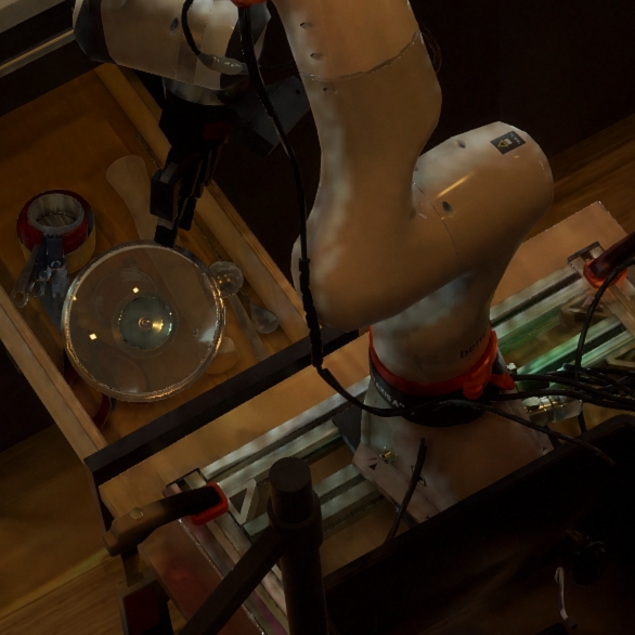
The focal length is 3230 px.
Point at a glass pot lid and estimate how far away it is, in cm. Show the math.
Location: (162, 341)
Edges: (61, 320), (225, 320)
Apparent span = 225 - 61 = 164 px
Physical span: about 17.3 cm
Distance = focal length * physical span / apparent span = 3230 * 17.3 / 164 = 340.7 cm
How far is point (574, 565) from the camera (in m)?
2.948
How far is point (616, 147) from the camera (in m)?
4.262
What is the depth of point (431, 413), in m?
3.003
